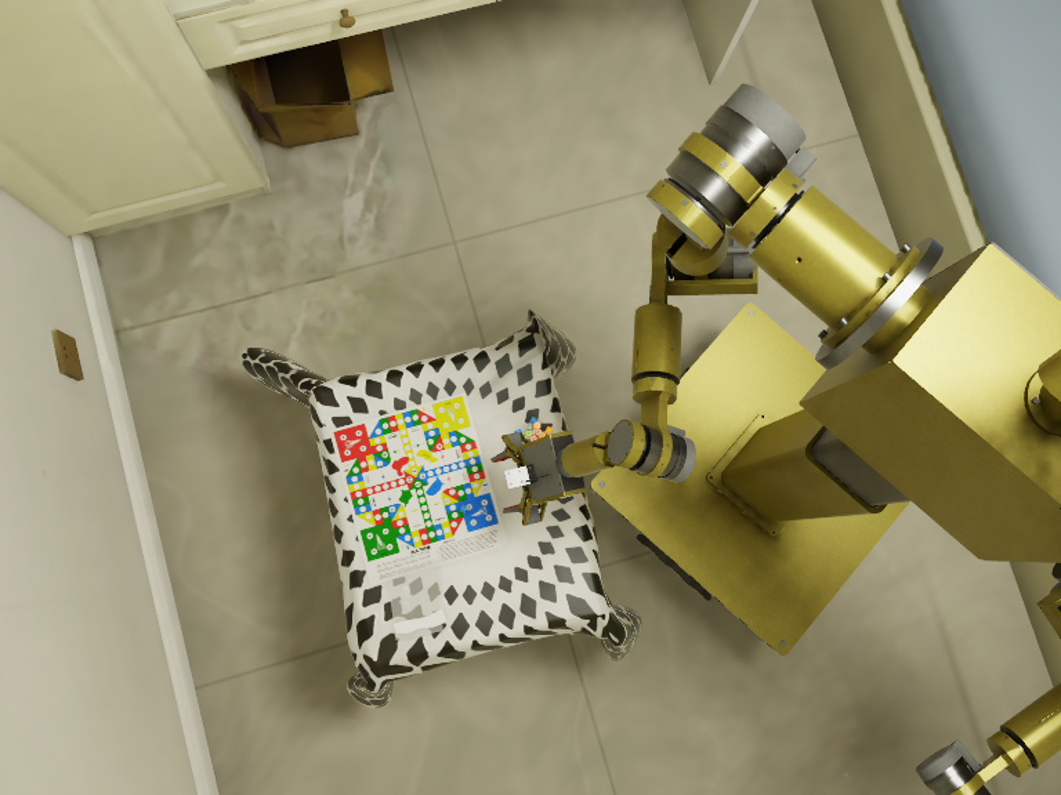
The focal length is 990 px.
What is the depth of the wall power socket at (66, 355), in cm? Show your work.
Real size ≈ 9.4 cm
Edges: (61, 331), (72, 377)
Size in pixels = √((72 − 61)² + (377 − 331)²) = 47 px
Distance = focal length × real size / size in pixels = 990 × 9.4 / 47 = 198.0 cm
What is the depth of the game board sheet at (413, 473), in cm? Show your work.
Real size ≈ 25.7 cm
Edges: (396, 411), (437, 557)
Size in pixels = √((437 − 396)² + (557 − 411)²) = 152 px
Distance = focal length × real size / size in pixels = 990 × 25.7 / 152 = 167.4 cm
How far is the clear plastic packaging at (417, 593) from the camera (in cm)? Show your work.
Real size ≈ 8.8 cm
Edges: (412, 566), (422, 618)
Size in pixels = √((422 − 412)² + (618 − 566)²) = 53 px
Distance = focal length × real size / size in pixels = 990 × 8.8 / 53 = 164.4 cm
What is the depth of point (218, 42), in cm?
162.4
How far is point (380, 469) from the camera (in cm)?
168.9
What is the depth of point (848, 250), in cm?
102.9
